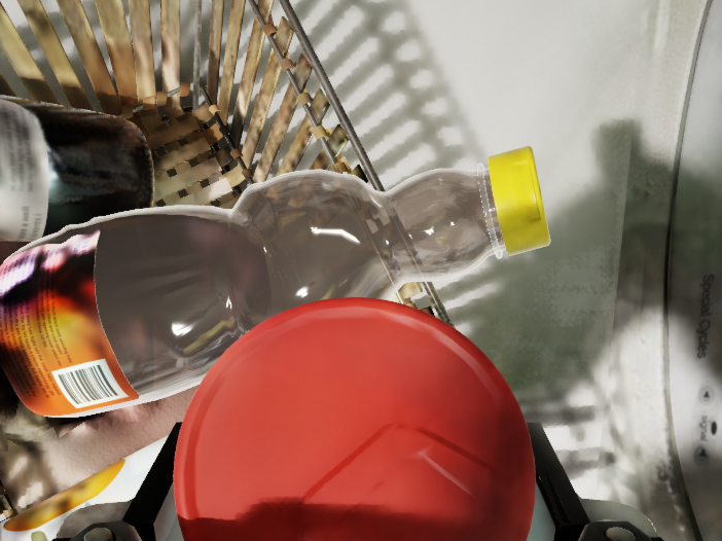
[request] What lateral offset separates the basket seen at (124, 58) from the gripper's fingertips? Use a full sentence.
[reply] The lateral move that lines the hand up with the basket seen at (124, 58) is 11.2 centimeters left.
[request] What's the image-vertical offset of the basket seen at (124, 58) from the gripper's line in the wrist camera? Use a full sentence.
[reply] To line the gripper up with the basket seen at (124, 58) in its own frame, it must move 8.2 centimeters up.
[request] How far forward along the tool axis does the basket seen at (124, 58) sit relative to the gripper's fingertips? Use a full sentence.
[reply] For the fingertips to be even with the basket seen at (124, 58), the arm must advance 22.1 centimeters.
